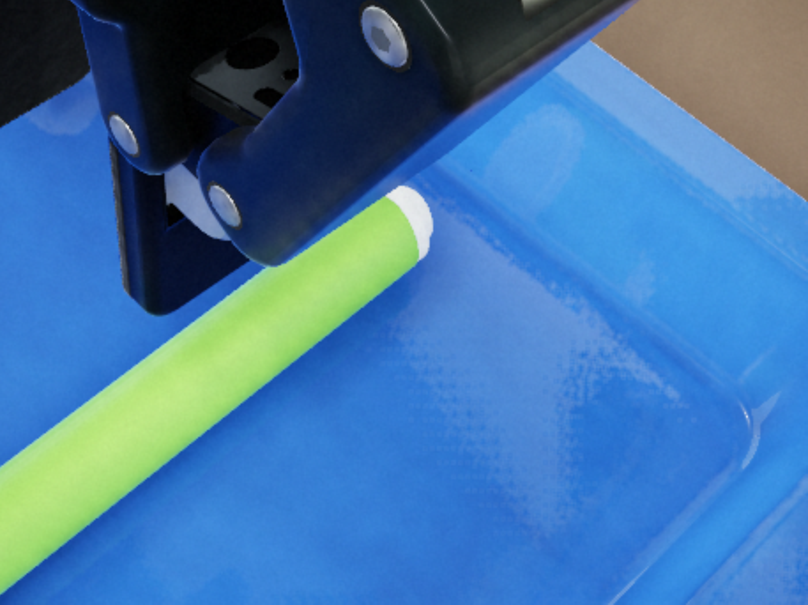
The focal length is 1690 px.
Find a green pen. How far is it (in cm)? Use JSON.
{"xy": [158, 428], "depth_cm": 26.5}
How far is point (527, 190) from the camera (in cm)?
30.8
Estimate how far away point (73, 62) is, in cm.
24.3
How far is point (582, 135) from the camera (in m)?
0.297
